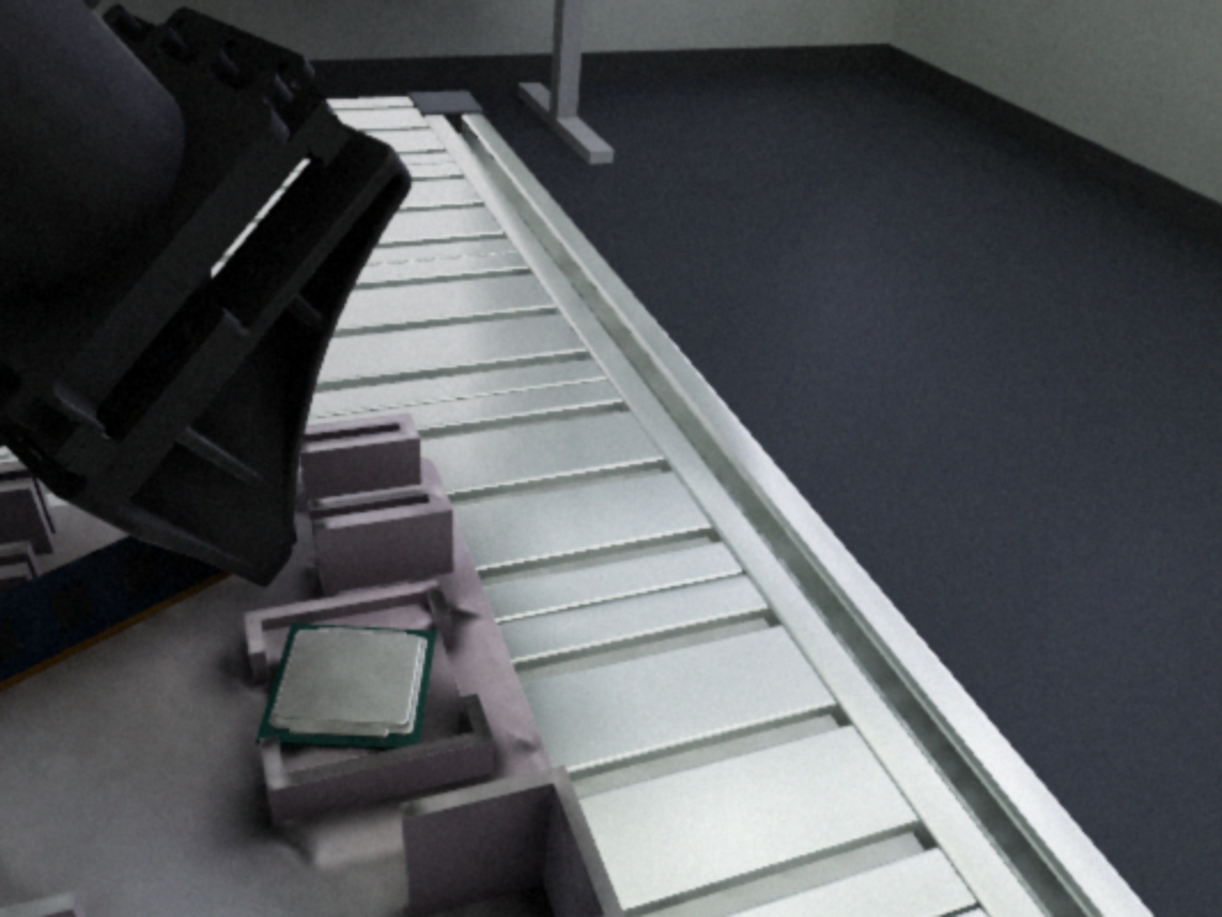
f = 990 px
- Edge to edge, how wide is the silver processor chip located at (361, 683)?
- 3.9 cm
